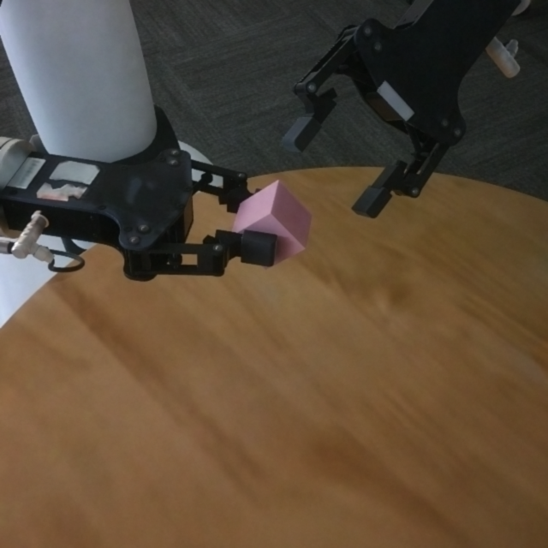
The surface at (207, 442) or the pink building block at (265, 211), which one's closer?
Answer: The pink building block at (265, 211)
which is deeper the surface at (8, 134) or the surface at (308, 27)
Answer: The surface at (308, 27)
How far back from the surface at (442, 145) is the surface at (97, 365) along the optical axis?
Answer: Roughly 7.0cm
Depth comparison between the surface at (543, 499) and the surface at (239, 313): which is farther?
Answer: The surface at (239, 313)
